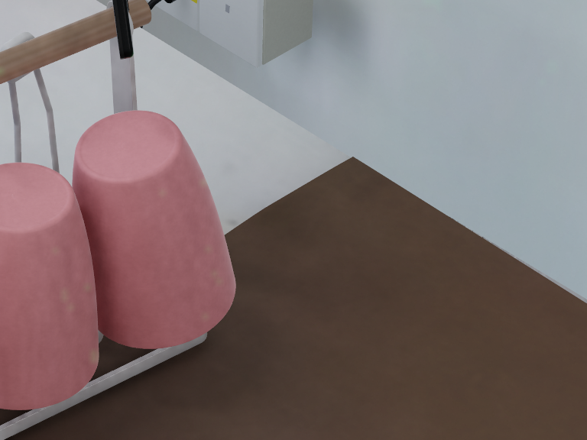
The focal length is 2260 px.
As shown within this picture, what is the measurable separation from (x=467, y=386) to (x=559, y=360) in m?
0.056

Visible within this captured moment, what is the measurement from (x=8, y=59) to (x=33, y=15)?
1.157ft

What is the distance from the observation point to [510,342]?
1231 millimetres

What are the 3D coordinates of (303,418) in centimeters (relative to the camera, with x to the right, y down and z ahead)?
(0.5, 10.4, 118.2)

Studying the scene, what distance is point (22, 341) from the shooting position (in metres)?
1.082

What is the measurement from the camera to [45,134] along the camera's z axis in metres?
1.365

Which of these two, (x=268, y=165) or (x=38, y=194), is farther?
(x=268, y=165)

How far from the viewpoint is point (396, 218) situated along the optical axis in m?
1.309

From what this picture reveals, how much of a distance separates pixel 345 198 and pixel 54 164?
0.595 feet

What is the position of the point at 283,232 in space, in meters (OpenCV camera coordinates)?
(-0.006, 0.007, 1.297)

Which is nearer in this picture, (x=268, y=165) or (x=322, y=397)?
(x=322, y=397)

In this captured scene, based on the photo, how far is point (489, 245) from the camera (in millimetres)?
1293

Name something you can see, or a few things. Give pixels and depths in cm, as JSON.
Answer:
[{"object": "pink cup", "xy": [175, 292], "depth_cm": 112.0}, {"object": "white cup rack", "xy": [85, 31], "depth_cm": 113.4}]

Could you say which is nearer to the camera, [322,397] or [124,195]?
[124,195]

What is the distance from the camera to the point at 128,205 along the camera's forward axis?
1.086 meters

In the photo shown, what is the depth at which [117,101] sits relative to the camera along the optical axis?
1.191 meters

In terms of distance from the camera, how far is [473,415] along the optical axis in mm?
1187

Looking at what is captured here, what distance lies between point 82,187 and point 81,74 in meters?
0.327
